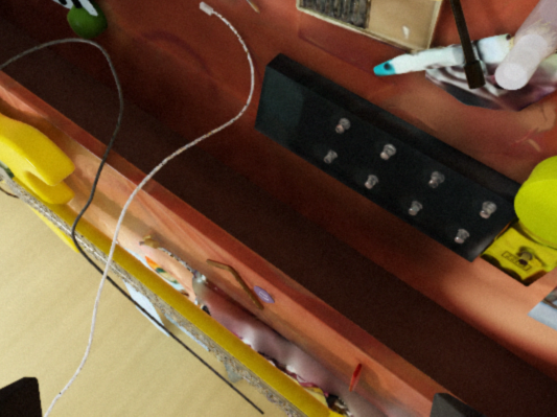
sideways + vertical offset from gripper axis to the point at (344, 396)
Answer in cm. The alignment correction needed for the point at (344, 396) in the tool frame is 10.5 cm to the right and 27.5 cm down.
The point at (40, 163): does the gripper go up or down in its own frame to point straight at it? Move down.
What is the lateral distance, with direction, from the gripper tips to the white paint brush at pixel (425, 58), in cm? 17.5 cm to the right or so.
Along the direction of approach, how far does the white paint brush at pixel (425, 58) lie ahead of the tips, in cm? Roughly 40.2 cm ahead of the tips.
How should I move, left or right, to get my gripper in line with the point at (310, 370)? For the point at (310, 370), it's right.
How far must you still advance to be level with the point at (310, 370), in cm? About 34.5 cm, forward only.
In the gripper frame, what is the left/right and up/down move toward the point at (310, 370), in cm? Shift 7.1 cm to the right and 25.5 cm down.
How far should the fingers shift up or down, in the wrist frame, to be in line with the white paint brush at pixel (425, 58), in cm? 6.7 cm up.
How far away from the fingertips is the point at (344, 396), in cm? Roughly 44.0 cm.
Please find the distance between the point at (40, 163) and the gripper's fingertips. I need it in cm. 44.5 cm in a straight line.
